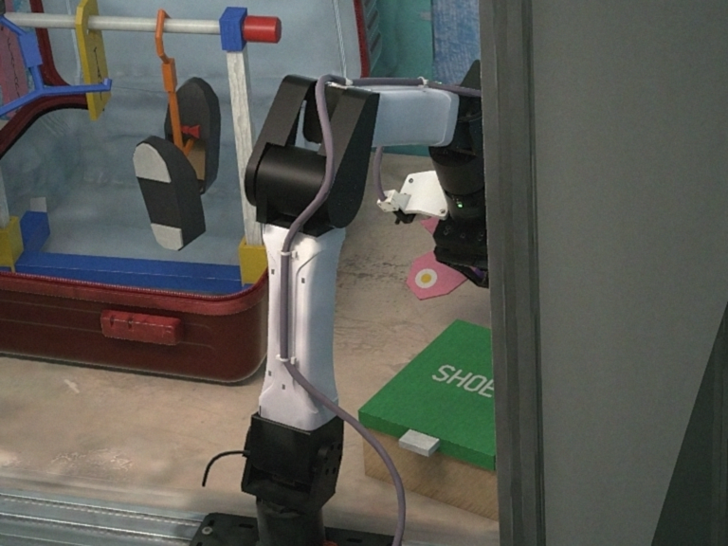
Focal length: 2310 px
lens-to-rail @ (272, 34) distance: 7.8 feet.
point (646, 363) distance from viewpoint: 7.2 feet.
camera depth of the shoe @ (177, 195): 8.0 feet.
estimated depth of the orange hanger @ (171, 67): 8.0 feet.
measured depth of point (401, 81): 7.1 feet.
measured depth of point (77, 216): 9.1 feet.
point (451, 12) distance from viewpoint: 9.1 feet.
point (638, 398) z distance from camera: 7.1 feet.
